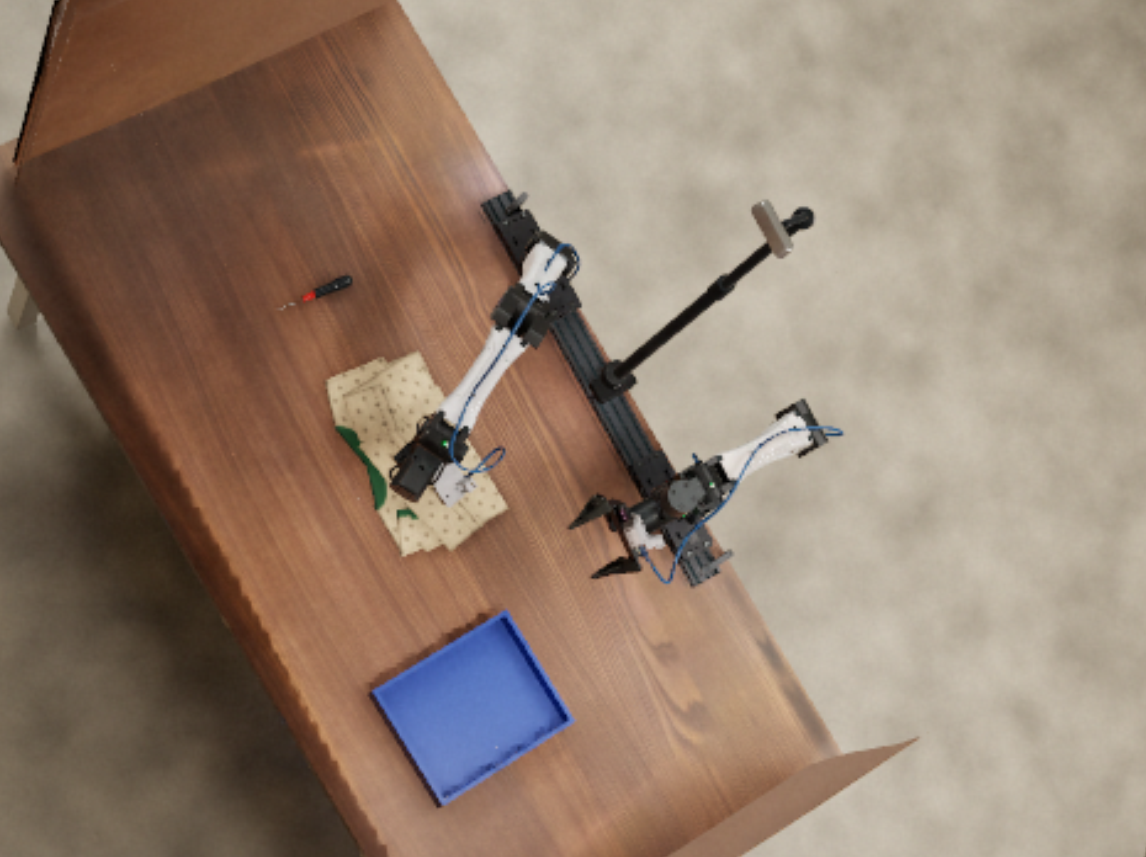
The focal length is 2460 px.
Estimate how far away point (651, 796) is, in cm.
437.9
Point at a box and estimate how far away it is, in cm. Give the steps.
Position in the image: (489, 671)
Endpoints: (403, 750), (541, 666)
Size in the image = √((541 − 403)² + (750 − 666)²) = 162 px
Real size ≈ 29.0 cm
Depth = focal length × real size / size in the image = 2460 × 29.0 / 162 = 440.4 cm
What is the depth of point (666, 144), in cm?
545.9
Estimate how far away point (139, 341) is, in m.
4.229
